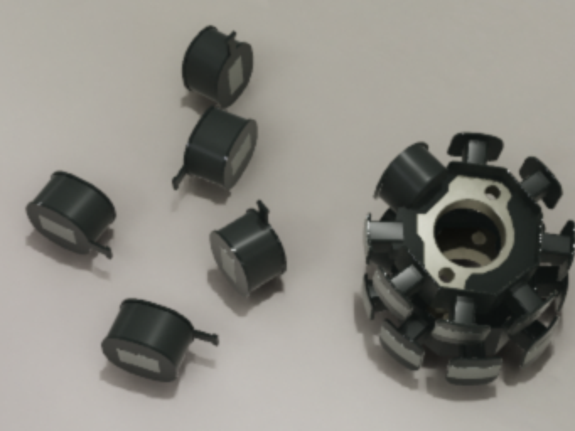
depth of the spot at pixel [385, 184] 63 cm.
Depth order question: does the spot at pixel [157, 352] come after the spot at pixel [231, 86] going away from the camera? No.
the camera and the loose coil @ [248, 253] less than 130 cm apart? Yes.
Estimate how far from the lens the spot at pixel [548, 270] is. 64 cm.
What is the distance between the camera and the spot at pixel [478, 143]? 64 cm.
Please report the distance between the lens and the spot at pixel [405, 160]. 62 cm.
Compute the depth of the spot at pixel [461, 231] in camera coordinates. 66 cm.
